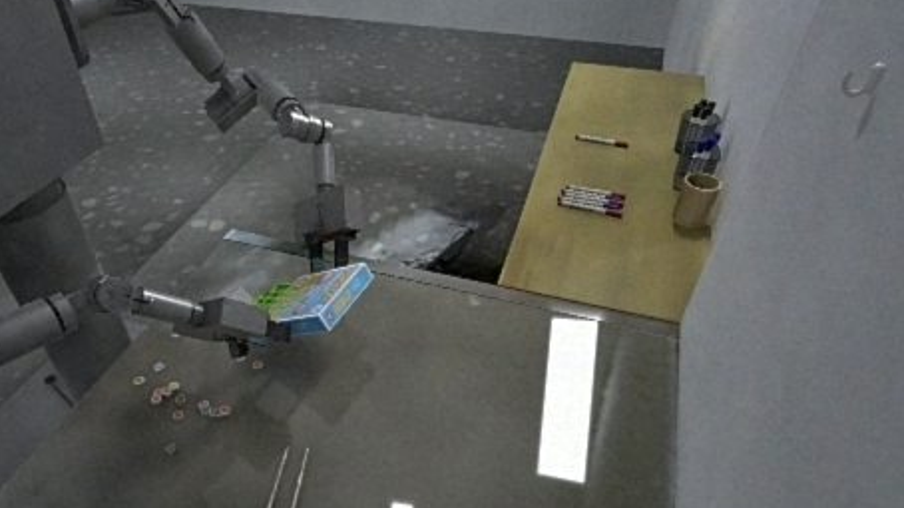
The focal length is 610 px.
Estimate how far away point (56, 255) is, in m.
1.045
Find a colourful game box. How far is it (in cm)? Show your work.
Location: (323, 297)
Opposite edges: (291, 326), (353, 265)
Size in pixels = sqrt((353 - 291)^2 + (326 - 265)^2) = 87 px
True size ≈ 16.2 cm
Distance from the camera = focal length * true size / size in pixels = 610 * 16.2 / 87 = 113.6 cm
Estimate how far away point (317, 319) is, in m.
1.016
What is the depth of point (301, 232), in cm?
122.8
